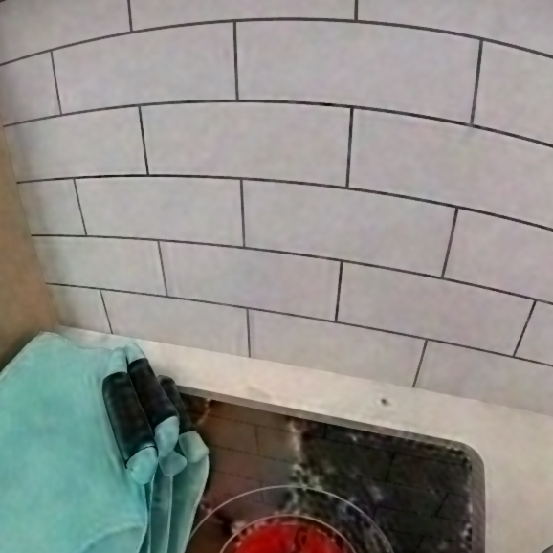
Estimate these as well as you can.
distance the turquoise folded cloth at pixel x=94, y=431 and point x=273, y=446
Answer in cm. A rough figure will do. Use a full sentence.
Taking depth into account, the turquoise folded cloth at pixel x=94, y=431 and point x=273, y=446 are 9 cm apart.
Estimate, in the real 3D scene, the distance from point x=62, y=123 to point x=401, y=141. Answer in cm. A rough figure will do. Tell me briefly.
distance from point x=62, y=123 to point x=401, y=141 is roughly 17 cm
Is it more than 9.6 cm from the camera to point x=62, y=123? Write 1 for yes and 0 for no.
1
What depth does the camera see the turquoise folded cloth at pixel x=94, y=431 at (cm)? A rough figure will do. Use a full sentence.
From the viewpoint of this photo, the turquoise folded cloth at pixel x=94, y=431 is 18 cm away.
